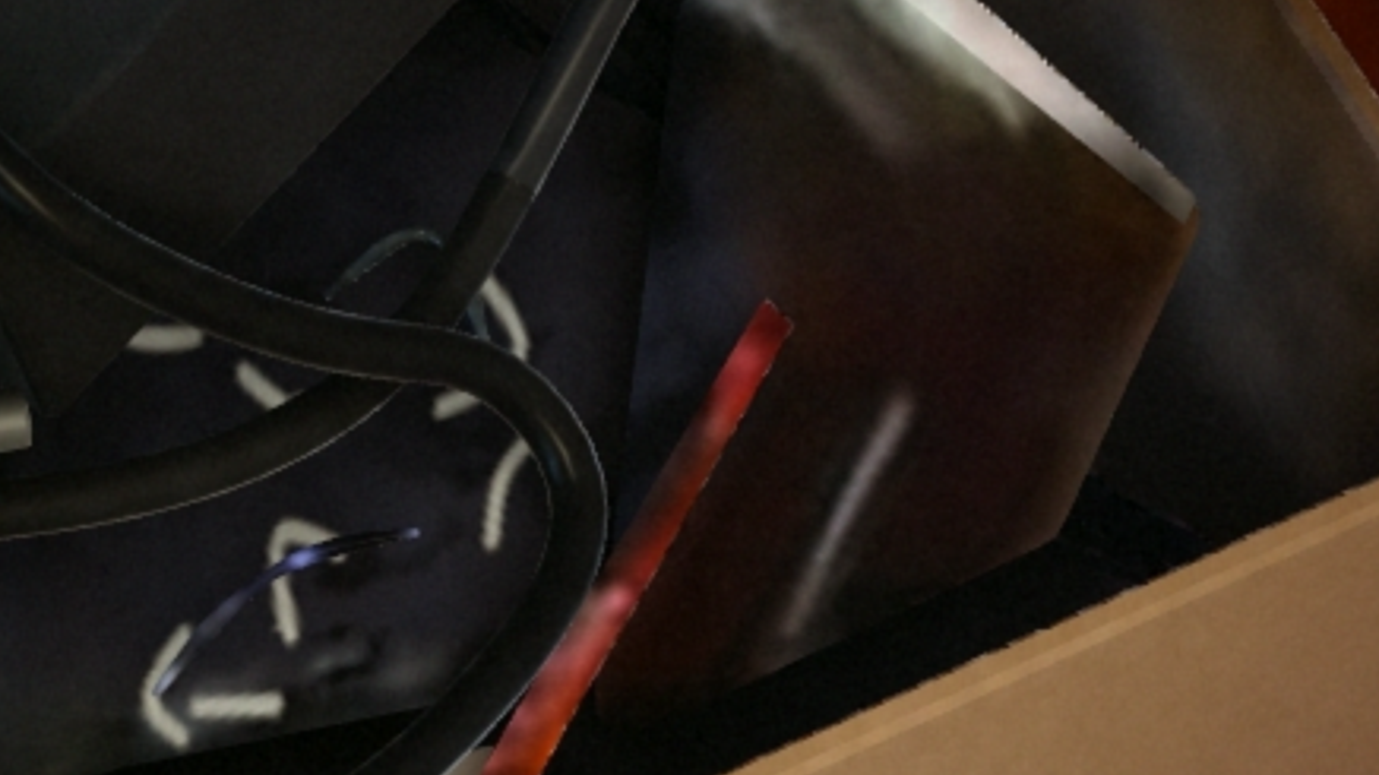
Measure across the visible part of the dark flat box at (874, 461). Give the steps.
Physical span ≈ 4.1 cm
Endpoints: (633, 391), (1065, 518)
Apparent span = √((1065 - 633)² + (518 - 391)²) = 450 px
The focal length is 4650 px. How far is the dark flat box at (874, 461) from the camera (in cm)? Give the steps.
Distance from the camera = focal length · physical span / apparent span = 4650 · 4.1 / 450 = 42.4 cm
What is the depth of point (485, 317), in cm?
43.7
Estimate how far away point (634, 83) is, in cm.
47.5
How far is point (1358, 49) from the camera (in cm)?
50.6
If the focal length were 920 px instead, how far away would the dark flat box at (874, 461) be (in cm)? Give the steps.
Distance from the camera = focal length · physical span / apparent span = 920 · 4.1 / 450 = 8.4 cm
